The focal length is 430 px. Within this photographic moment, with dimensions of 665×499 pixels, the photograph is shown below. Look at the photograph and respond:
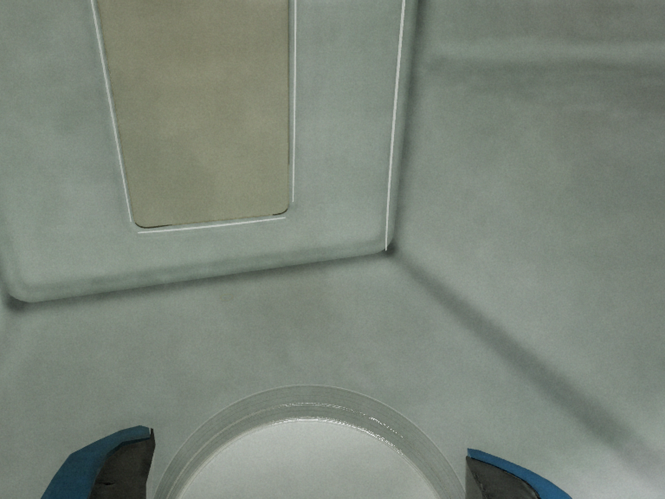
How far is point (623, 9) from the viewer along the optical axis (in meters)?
0.164

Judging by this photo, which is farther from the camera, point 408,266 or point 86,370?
point 408,266

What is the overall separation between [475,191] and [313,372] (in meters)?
0.133

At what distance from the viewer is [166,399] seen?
0.629 ft

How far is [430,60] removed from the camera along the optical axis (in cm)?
27.3

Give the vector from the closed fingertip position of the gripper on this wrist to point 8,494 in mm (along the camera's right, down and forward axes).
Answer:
(-110, 17, 9)

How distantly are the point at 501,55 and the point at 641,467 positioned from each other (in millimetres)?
189

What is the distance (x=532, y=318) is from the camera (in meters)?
0.222

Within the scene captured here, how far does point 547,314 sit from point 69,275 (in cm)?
26.8

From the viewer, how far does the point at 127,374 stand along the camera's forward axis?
0.205 meters

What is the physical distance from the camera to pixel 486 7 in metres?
0.223

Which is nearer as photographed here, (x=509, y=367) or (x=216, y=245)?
(x=509, y=367)

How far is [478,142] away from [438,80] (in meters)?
0.053

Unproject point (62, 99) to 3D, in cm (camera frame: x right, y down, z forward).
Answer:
(-14.4, -8.0, 21.9)

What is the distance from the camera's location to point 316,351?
22.9cm

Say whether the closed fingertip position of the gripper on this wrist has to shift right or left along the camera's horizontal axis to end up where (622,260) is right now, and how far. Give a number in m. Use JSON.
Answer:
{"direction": "right", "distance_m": 0.118}

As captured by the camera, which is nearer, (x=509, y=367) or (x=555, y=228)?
(x=555, y=228)

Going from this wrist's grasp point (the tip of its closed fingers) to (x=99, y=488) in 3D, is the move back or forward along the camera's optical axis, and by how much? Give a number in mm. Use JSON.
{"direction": "back", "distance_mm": 46}

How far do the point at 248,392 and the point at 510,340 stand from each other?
0.456ft

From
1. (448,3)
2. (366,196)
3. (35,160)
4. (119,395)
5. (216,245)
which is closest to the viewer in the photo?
(119,395)

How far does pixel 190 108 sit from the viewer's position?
9.61 inches

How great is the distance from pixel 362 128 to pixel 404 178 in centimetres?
4.9

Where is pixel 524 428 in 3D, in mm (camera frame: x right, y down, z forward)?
(81, 76, 190)

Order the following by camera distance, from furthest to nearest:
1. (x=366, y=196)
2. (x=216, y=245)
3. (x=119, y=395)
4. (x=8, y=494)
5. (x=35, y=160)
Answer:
(x=366, y=196) → (x=216, y=245) → (x=35, y=160) → (x=119, y=395) → (x=8, y=494)

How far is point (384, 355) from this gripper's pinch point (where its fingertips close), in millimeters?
98

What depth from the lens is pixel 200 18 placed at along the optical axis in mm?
228

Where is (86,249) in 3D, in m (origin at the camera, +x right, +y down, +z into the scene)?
(-0.152, 0.000, 0.254)
